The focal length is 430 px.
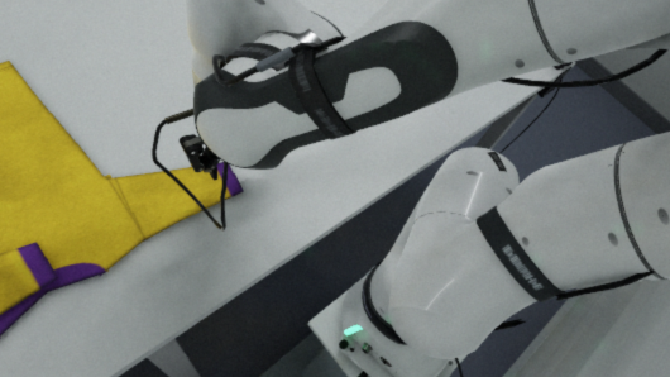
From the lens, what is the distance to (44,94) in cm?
74.9

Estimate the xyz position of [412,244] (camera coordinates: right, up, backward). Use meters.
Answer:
(0.082, -0.059, -0.445)

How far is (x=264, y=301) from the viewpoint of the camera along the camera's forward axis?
4.539 feet

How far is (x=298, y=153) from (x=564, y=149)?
5.429ft

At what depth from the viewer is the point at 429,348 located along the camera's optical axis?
0.402 m

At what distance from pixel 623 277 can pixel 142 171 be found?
0.666m

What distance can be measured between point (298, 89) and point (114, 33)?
0.690 m

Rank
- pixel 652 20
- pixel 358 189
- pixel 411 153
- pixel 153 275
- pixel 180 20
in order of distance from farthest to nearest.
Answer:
pixel 180 20 > pixel 411 153 > pixel 358 189 > pixel 153 275 > pixel 652 20

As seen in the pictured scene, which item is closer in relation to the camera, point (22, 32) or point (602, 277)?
point (602, 277)

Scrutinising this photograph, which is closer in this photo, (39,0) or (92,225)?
(92,225)

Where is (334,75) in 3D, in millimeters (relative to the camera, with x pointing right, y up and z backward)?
(0, 78, -296)

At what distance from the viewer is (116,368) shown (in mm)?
568

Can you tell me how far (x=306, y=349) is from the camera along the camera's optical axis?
4.332 feet

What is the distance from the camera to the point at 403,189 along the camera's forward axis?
169.0 cm

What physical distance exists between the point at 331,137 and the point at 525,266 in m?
0.195

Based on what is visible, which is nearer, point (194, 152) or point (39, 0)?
point (194, 152)

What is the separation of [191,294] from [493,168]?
44.7 cm

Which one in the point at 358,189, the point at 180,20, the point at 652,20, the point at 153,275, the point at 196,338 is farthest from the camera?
the point at 196,338

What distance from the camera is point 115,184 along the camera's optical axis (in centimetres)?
68.7

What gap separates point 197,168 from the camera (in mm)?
623

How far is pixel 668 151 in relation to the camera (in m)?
0.279

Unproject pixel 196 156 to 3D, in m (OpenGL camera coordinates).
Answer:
(-0.186, 0.044, -0.596)

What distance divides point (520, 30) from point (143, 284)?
0.580 metres
